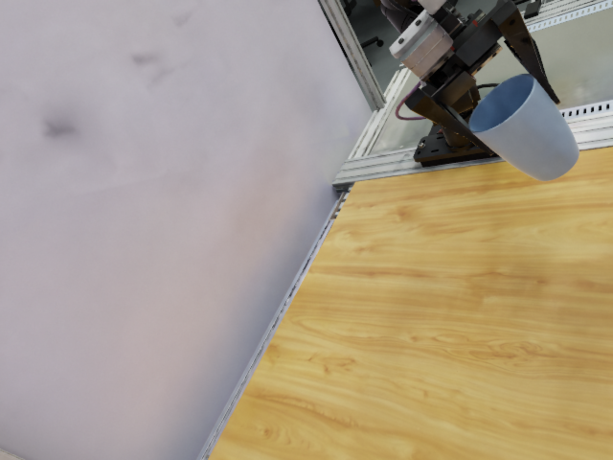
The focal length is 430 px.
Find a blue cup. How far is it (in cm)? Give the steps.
Position in the image: (542, 150)
Endpoints: (490, 92), (568, 171)
Apparent span = √((568 − 490)² + (171 − 92)²) = 111 px
Actual span ≈ 12.2 cm
Distance from the camera = focal length × actual span / apparent span = 430 × 12.2 / 111 = 47.3 cm
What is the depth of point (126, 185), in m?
0.64
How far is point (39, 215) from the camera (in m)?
0.55
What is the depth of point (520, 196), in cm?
68.6
